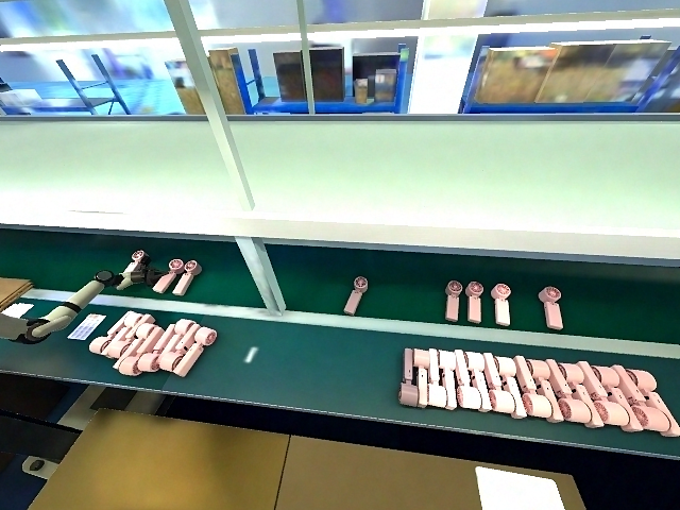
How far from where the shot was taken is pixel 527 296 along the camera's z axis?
1.093 metres

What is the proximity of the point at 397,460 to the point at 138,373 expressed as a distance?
38.15 inches

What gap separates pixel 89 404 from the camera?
1374 mm

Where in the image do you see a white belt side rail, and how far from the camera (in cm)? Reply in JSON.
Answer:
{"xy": [364, 324], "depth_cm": 101.4}

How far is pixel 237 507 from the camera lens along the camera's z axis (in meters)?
0.754

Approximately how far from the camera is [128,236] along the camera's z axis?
4.907 feet

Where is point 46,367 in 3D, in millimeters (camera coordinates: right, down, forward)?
(-1127, 430, 935)

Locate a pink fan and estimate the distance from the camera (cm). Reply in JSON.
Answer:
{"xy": [175, 268], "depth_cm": 121.5}

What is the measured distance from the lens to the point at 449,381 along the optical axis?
0.803 m

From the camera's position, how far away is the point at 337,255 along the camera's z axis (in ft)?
4.328

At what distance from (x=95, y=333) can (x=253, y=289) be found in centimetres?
65.6

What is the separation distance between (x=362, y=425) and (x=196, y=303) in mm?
1144

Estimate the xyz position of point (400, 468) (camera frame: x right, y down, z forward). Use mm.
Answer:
(198, 703, 804)

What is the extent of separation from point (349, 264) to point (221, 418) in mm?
1220

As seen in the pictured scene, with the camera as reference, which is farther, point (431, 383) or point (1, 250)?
point (1, 250)

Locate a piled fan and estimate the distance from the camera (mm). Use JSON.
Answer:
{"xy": [203, 335], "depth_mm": 940}

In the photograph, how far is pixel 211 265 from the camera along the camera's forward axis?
130.2cm

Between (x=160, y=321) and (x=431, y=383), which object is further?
(x=160, y=321)

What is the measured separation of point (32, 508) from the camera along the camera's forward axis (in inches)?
30.22
